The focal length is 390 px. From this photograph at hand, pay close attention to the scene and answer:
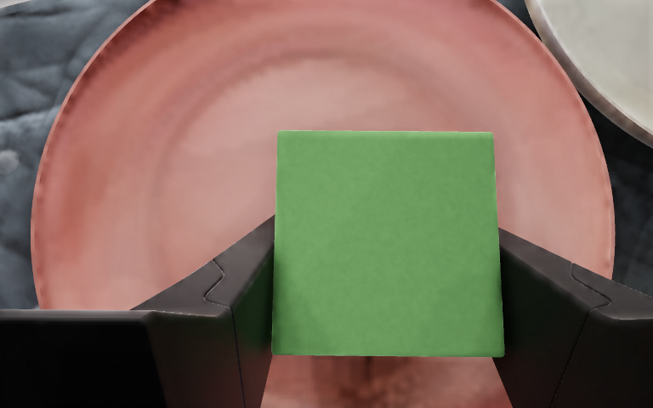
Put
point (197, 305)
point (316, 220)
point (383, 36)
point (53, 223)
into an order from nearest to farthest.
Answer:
point (197, 305)
point (316, 220)
point (53, 223)
point (383, 36)

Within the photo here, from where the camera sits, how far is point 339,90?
6.37 inches

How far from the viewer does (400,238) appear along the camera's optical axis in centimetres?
8.5

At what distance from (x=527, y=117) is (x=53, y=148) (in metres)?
0.175

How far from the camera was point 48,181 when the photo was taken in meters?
0.136

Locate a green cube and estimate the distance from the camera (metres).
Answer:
(415, 202), 0.086 metres

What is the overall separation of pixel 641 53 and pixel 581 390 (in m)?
0.165

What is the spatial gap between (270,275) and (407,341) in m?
0.032

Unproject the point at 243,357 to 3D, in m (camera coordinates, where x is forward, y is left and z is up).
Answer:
(0.069, 0.015, -0.027)

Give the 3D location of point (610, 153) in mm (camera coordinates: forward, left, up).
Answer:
(166, -121, 22)

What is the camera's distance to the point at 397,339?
8.2 cm

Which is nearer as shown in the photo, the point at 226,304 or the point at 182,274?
the point at 226,304

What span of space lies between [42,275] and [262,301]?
97mm

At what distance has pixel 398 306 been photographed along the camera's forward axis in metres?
0.083

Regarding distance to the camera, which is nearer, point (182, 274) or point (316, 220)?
point (316, 220)

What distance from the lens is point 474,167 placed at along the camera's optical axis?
87mm

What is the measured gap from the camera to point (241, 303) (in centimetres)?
6.5

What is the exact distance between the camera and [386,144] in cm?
8.8
